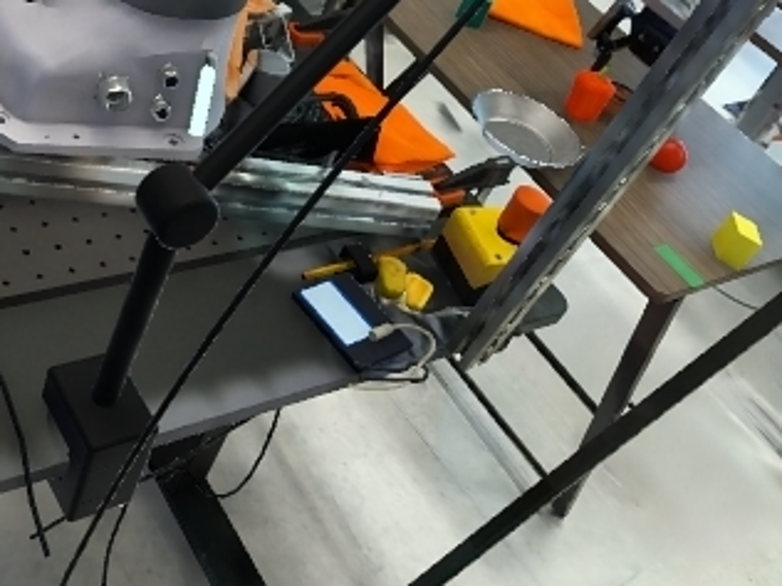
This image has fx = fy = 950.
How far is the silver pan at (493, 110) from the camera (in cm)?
107.0
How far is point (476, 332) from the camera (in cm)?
78.1
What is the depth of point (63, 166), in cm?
72.6
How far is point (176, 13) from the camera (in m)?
0.691
